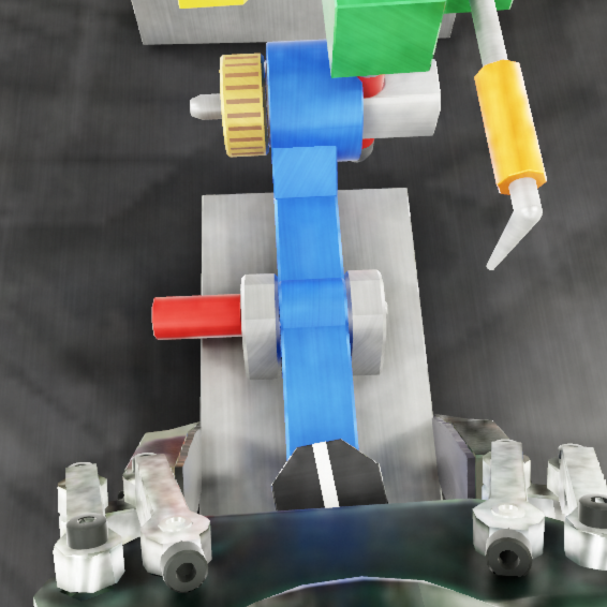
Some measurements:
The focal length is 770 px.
Could you check if the point at [53, 409] is closer to the camera than 150 millimeters? Write 1 for yes and 0 for no.
0
Need depth of the nut @ [234, 95] from the camera. Measure in mm.
206
Quick sanity check: the scriber @ [503, 94] more than 70 millimeters out from the camera? Write 1 for yes and 0 for no.
1
